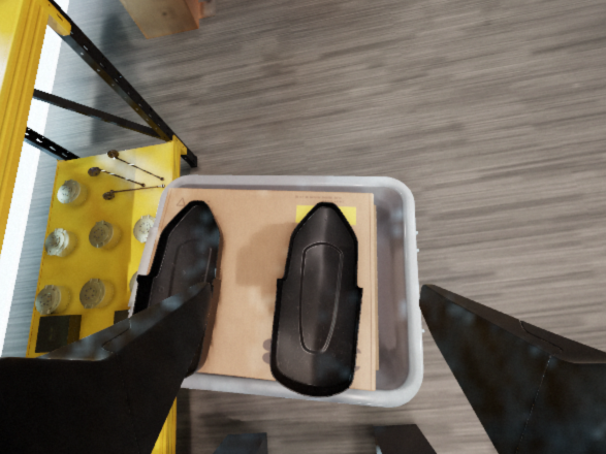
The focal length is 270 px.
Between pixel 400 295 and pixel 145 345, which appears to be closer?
pixel 145 345

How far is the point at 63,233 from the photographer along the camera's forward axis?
0.941 metres

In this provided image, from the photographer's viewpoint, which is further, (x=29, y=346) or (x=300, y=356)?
(x=29, y=346)

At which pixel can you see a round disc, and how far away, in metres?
[91,293], 0.861 metres

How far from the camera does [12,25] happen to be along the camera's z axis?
51.5 centimetres

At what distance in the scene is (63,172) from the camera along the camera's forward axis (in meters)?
1.064

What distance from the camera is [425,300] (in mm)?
108

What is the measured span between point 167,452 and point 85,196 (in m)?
0.914

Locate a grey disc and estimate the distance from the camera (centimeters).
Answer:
[52, 301], 86.9 centimeters

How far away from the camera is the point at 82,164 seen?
1066 millimetres

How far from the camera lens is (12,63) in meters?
0.497

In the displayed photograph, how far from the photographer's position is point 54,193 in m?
1.043

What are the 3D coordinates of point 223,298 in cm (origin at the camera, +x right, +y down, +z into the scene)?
(-14.7, 13.3, 49.7)

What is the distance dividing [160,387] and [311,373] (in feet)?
1.377

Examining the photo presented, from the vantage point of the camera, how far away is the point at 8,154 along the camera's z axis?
0.469 m

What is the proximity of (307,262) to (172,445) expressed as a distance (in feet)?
2.488

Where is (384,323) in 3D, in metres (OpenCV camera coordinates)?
(0.190, 0.226, 0.639)

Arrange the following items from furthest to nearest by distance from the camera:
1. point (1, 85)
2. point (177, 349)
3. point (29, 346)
point (29, 346)
point (1, 85)
point (177, 349)

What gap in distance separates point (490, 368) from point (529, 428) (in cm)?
1.4
